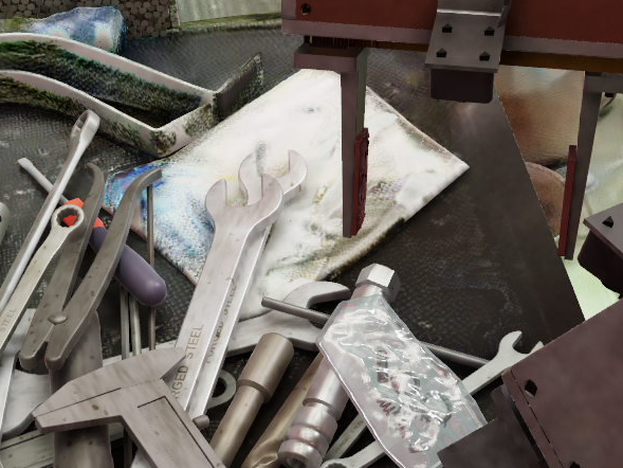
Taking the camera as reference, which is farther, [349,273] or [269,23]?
[269,23]

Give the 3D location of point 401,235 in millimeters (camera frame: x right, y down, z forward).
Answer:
(48, 1, 721)

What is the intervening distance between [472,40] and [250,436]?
0.223m

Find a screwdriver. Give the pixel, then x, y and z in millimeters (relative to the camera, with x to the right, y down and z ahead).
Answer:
(135,271), at (-87, 19, 671)

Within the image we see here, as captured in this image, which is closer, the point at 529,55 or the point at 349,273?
the point at 529,55

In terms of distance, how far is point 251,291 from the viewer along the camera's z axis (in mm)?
688

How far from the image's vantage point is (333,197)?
2.400ft

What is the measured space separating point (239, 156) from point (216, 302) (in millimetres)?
122

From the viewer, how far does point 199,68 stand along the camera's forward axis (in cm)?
81.9

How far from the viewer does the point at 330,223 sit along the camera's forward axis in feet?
2.361

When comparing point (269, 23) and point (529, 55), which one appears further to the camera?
point (269, 23)

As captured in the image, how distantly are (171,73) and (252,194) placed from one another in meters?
0.130

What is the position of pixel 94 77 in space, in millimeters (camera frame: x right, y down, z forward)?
(-125, -90, 792)

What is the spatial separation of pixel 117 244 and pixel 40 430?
0.125 meters

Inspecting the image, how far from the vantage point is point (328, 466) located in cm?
60.6

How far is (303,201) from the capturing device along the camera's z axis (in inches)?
28.75

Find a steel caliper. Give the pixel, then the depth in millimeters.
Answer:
[180, 457], 588 millimeters

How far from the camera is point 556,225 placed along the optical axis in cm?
179.0

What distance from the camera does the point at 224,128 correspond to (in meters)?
0.770
